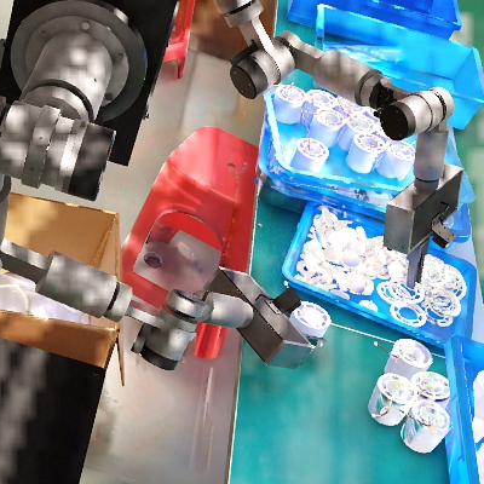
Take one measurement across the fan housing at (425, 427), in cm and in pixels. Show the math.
True span ≈ 7.2 cm
Opposite edges: (418, 400), (432, 450)
Apparent span = √((432 − 418)² + (450 − 400)²) = 52 px
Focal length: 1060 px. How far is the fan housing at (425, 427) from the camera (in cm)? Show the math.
Depth = focal length × true span ÷ apparent span = 1060 × 7.2 ÷ 52 = 146.8 cm
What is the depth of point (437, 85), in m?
2.423
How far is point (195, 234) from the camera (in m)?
2.893
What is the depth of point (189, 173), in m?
2.463
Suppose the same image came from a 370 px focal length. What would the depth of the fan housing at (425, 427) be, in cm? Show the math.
Depth = focal length × true span ÷ apparent span = 370 × 7.2 ÷ 52 = 51.2 cm
